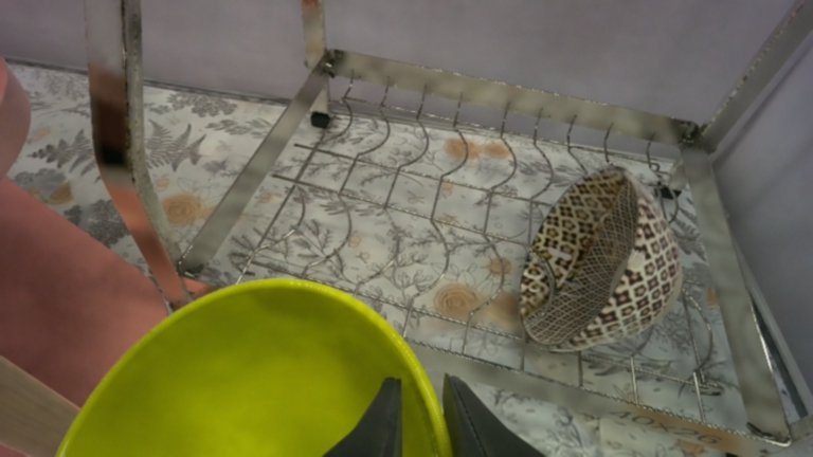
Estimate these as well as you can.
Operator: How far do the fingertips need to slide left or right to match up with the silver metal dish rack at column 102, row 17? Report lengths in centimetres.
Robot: left by 13.2 cm
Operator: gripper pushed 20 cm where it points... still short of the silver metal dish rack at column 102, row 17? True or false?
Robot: false
